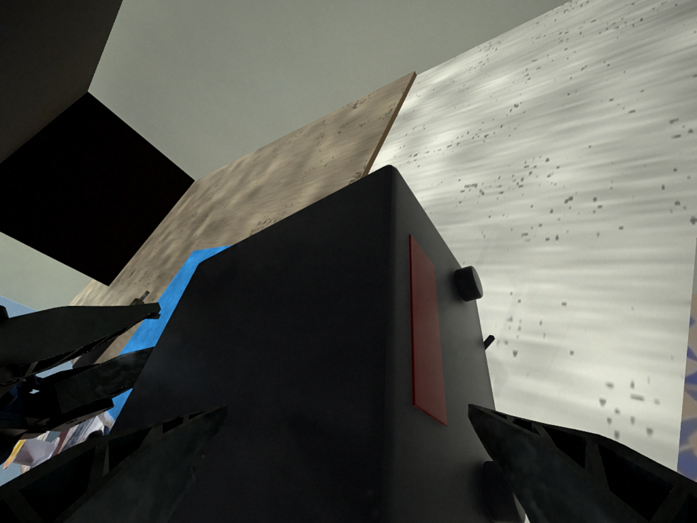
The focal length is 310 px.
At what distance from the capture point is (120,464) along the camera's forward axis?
0.207 feet

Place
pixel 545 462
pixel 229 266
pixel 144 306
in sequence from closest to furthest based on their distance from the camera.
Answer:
pixel 545 462 → pixel 144 306 → pixel 229 266

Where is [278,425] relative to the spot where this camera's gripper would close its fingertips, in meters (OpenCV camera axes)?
(-0.025, 0.006, 0.002)

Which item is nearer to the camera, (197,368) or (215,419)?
(215,419)

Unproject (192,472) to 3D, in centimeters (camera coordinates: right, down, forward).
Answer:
(-4.3, 5.8, 8.6)

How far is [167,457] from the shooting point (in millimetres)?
75

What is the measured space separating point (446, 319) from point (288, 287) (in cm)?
8.3

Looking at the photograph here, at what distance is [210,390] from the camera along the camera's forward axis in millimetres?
147

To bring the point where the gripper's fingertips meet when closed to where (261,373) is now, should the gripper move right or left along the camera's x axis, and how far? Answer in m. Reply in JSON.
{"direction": "left", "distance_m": 0.037}

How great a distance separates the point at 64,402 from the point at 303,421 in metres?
0.220

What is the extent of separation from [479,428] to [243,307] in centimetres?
12.8

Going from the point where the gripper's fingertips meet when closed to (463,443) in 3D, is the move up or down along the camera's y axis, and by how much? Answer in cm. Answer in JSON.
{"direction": "down", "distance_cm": 2.4}

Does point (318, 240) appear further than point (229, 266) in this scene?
No

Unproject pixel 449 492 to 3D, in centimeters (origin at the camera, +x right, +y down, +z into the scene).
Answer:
(3.5, 7.9, 10.7)

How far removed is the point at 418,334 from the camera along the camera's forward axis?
0.407 feet

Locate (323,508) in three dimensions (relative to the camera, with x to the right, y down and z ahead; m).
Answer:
(-0.007, 0.067, 0.085)

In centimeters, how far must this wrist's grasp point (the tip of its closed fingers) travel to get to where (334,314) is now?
3.6

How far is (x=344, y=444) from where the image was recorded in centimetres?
9.2

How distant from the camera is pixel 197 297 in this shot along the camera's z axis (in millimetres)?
223

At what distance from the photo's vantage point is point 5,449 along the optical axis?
17.9 cm

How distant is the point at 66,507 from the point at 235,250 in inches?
7.04

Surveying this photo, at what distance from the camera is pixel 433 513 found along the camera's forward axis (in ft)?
0.311

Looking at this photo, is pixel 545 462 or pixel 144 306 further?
pixel 144 306

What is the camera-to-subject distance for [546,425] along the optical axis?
0.084m

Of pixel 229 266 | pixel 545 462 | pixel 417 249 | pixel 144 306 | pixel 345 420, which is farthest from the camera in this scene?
pixel 229 266

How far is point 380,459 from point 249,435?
0.056 m
